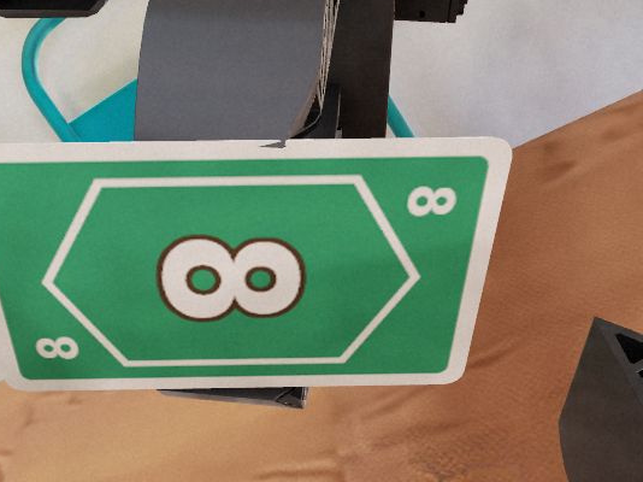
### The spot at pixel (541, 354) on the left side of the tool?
nope

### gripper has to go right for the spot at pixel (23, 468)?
nope

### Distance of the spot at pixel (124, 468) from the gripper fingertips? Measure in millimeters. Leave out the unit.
363

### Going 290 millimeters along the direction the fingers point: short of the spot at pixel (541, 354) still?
nope

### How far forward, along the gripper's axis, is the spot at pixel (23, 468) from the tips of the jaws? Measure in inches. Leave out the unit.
8.0

